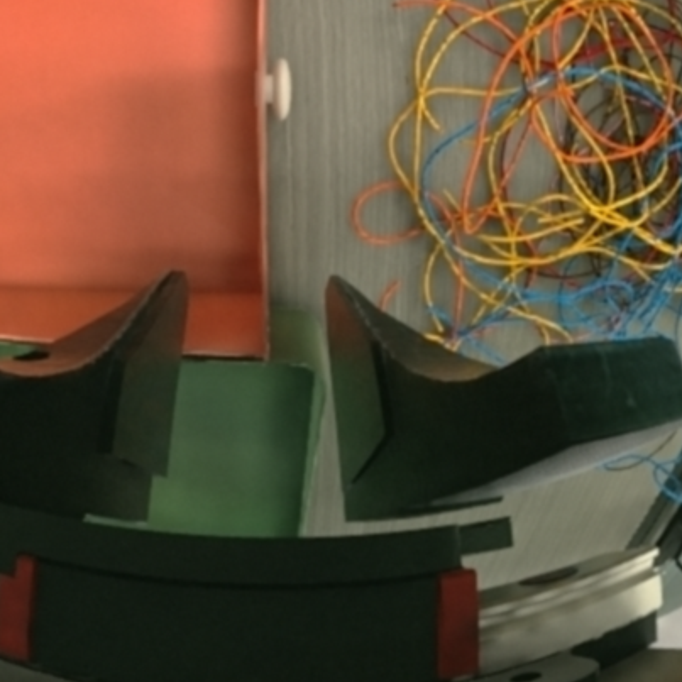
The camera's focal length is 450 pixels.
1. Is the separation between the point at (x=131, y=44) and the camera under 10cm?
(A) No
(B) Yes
A
